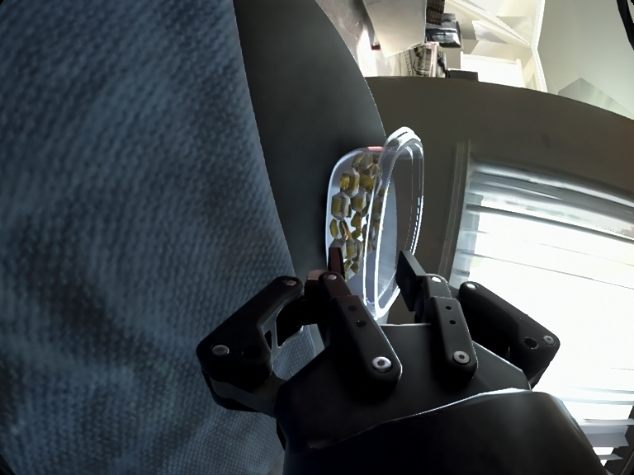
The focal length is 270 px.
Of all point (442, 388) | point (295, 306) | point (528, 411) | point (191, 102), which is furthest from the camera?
point (295, 306)

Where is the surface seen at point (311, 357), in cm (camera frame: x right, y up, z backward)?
(-0.5, -11.1, -23.4)

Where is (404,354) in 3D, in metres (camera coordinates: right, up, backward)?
(0.028, -0.037, -0.078)

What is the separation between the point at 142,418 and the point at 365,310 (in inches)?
4.48

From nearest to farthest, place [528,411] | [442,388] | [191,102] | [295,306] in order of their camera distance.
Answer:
[528,411]
[442,388]
[191,102]
[295,306]

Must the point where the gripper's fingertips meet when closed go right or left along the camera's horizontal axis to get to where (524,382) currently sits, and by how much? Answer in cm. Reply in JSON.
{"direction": "right", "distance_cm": 3.4}

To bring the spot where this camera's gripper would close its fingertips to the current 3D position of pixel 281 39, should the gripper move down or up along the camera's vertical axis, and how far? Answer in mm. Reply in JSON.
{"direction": "up", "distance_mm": 134}

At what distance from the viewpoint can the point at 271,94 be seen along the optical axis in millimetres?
138

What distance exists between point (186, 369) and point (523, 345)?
147 millimetres

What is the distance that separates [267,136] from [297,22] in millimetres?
85

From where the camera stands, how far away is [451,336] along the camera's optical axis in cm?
7.8

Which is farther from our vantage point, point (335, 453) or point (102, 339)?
point (102, 339)

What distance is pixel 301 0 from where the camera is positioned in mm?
134

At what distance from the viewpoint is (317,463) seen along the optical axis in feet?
0.121

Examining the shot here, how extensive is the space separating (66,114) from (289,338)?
4.77 inches

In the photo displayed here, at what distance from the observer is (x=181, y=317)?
4.11 inches

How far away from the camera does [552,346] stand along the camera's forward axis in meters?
0.070

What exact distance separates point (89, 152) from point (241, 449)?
0.218m

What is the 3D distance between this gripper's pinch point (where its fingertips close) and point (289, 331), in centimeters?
7.3

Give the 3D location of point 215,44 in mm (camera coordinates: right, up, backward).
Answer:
(-41, 79, -86)

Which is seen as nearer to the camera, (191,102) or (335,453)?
(335,453)

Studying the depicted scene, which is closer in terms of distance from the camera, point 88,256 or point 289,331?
point 88,256

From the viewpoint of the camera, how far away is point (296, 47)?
5.70 inches

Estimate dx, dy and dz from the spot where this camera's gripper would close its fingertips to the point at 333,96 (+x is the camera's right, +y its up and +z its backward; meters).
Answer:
(-0.019, 0.129, -0.030)

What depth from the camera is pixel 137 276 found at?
83mm

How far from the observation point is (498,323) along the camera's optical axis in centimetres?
9.6
